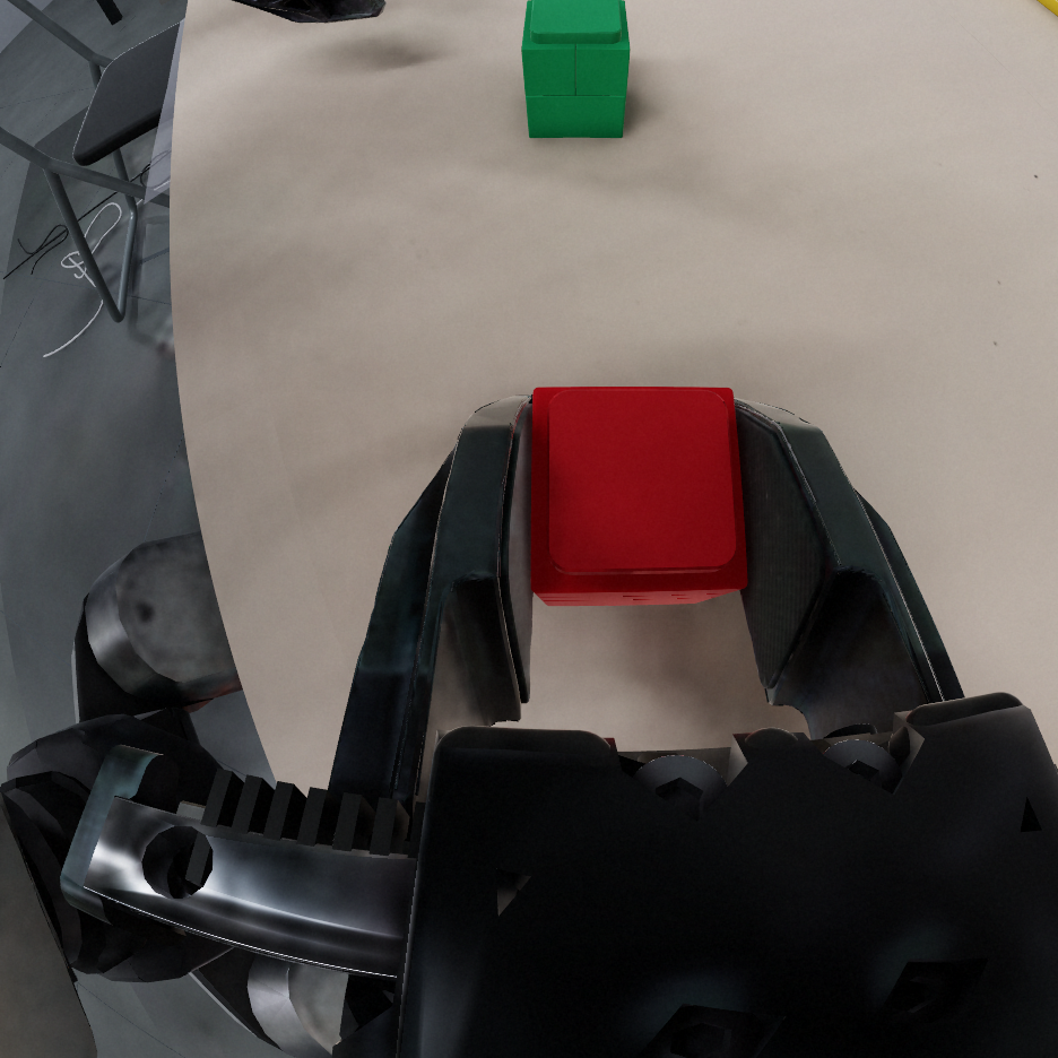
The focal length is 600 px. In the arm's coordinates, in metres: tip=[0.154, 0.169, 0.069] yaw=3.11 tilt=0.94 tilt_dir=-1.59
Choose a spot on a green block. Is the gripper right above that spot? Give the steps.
Green block: at (575, 75)
Going straight down, the gripper lands at: (613, 473)
Gap right in the picture ~ -0.011 m
Gap up in the picture ~ 0.118 m
Picture right, in the arm's axes = (cos(yaw), sin(yaw)) = (cos(3.11), sin(3.11)) = (-1.000, 0.032)
Picture up, in the arm's axes = (-sin(yaw), cos(yaw)) = (-0.032, -1.000)
Move = gap right * picture right + gap up * picture up = -0.011 * (-1.000, 0.032) + 0.118 * (-0.032, -1.000) = (0.007, -0.118) m
Target = tip + move = (0.154, 0.169) + (0.007, -0.118) = (0.161, 0.051) m
Distance to move = sqrt(0.007**2 + (-0.118)**2) = 0.118 m
Lined up (within 0.02 m)? 0.118 >= 0.02, so no
